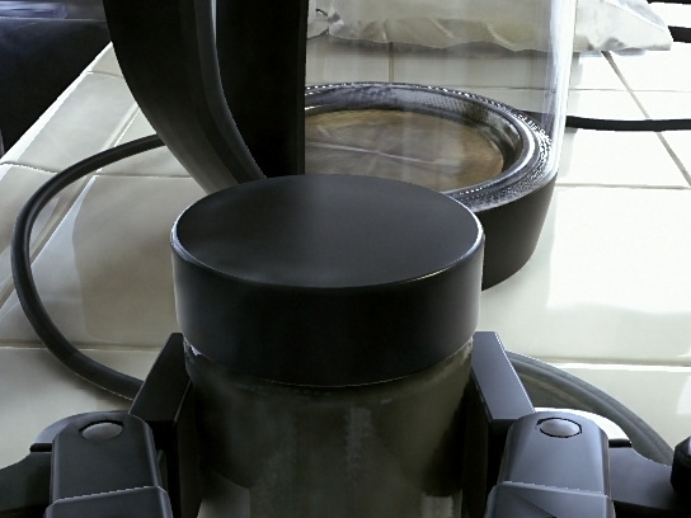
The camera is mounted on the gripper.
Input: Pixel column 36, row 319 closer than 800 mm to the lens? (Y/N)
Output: Y
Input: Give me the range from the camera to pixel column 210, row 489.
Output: Maybe 138 mm.
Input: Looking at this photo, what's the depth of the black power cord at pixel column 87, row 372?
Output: Depth: 321 mm.
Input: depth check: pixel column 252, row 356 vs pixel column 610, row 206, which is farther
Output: Farther: pixel column 610, row 206
